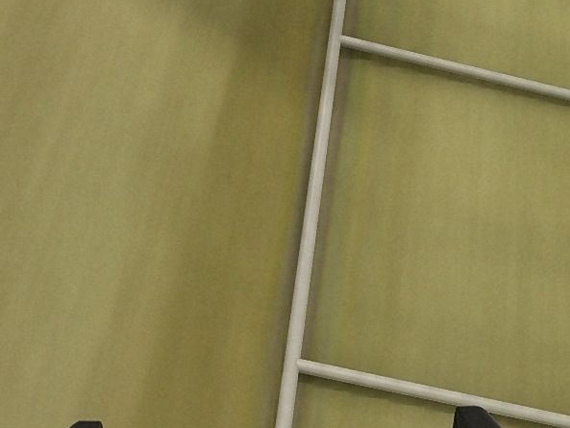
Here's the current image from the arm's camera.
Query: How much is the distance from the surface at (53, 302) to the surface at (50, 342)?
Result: about 1.2cm
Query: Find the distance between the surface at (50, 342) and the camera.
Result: about 25.5cm
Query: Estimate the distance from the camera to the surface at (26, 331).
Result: about 25.6cm
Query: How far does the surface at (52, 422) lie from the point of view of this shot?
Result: about 24.3cm
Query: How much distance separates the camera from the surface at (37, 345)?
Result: about 25.4cm
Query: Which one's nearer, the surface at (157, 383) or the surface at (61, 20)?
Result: the surface at (157, 383)
